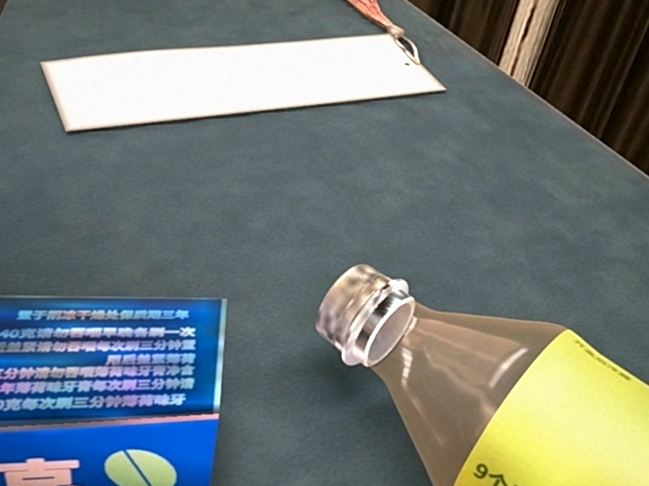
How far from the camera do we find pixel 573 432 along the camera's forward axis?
0.656 feet

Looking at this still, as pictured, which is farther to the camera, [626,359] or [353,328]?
[626,359]

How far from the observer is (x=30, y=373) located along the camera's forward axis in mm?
195

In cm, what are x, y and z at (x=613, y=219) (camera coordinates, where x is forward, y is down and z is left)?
(38.4, -1.1, -13.9)

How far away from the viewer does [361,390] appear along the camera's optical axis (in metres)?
0.275

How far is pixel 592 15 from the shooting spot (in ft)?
3.437

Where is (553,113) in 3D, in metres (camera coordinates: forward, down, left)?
(0.460, -0.075, -0.132)

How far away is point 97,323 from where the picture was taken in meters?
0.211

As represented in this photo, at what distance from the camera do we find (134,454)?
19.8cm

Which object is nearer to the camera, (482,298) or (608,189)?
(482,298)

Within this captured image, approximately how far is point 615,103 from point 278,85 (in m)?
0.715

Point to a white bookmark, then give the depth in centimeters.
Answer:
(265, 75), 43.3 centimeters

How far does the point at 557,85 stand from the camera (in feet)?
3.709

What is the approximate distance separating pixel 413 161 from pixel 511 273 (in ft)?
0.280

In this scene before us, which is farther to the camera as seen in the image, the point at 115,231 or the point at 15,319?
the point at 115,231

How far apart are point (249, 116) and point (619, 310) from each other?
197mm

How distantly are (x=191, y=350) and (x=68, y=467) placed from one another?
40 millimetres

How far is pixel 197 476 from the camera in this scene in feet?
0.688
